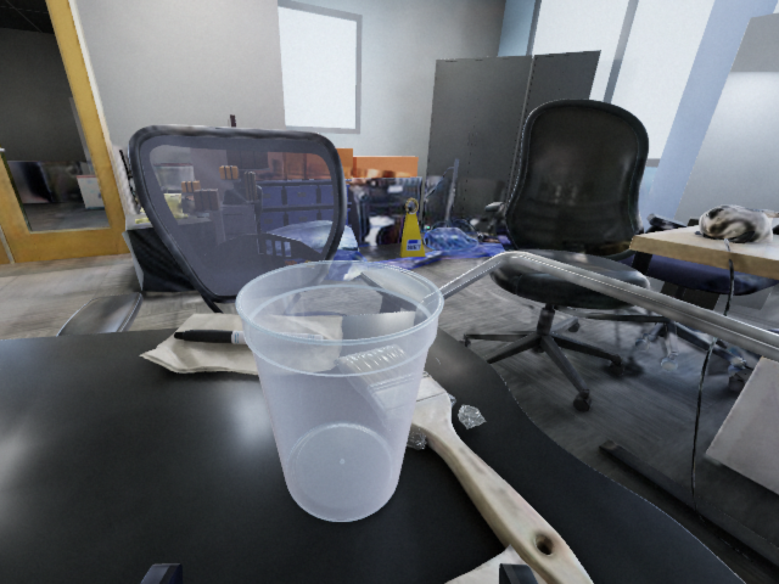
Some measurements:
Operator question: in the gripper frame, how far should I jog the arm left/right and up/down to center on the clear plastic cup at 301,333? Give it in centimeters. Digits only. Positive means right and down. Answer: [-2.7, -4.5]
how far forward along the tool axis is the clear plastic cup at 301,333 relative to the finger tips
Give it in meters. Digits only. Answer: 0.098
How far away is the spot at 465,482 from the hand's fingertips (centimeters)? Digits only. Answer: 9.9
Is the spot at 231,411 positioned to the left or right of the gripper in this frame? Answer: left
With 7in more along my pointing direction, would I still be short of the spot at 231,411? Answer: no
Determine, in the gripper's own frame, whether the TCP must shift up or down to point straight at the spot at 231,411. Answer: down
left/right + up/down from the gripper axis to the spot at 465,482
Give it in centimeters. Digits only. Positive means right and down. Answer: [6.4, 2.9]
